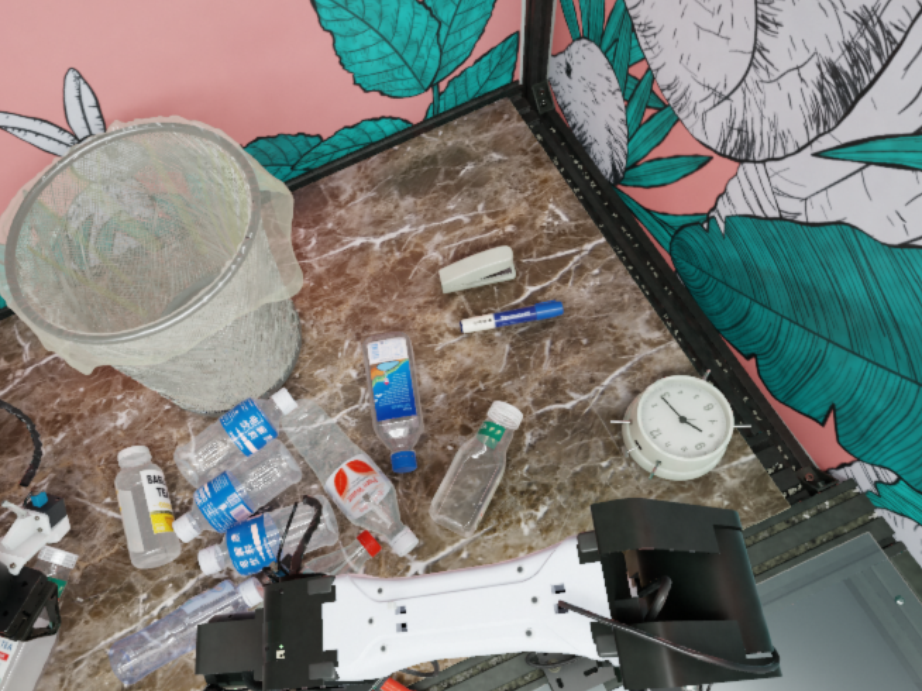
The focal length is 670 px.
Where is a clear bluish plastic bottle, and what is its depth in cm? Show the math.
Location: (136, 662)
Opposite edges: (112, 670), (241, 595)
Span in the image = sqrt((241 - 112)^2 + (670 - 595)^2) = 149 px
Real span ≈ 16.0 cm
Distance from the camera = focal length * real span / span in the image = 670 * 16.0 / 149 = 71.9 cm
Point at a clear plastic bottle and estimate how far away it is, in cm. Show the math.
Location: (148, 523)
Opposite edges: (132, 454), (159, 566)
Span in the image = sqrt((159 - 132)^2 + (566 - 454)^2) = 115 px
Real span ≈ 14.4 cm
Distance from the camera = focal length * real span / span in the image = 670 * 14.4 / 115 = 83.9 cm
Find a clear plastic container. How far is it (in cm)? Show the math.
Location: (470, 474)
Opposite edges: (447, 528), (504, 414)
Span in the image = sqrt((504 - 447)^2 + (528 - 414)^2) = 127 px
Real span ≈ 15.1 cm
Distance from the camera = focal length * real span / span in the image = 670 * 15.1 / 127 = 79.7 cm
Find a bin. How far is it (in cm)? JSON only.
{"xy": [141, 374], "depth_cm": 74.2}
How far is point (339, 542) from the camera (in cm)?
82.2
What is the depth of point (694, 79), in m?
0.73
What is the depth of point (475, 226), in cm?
96.5
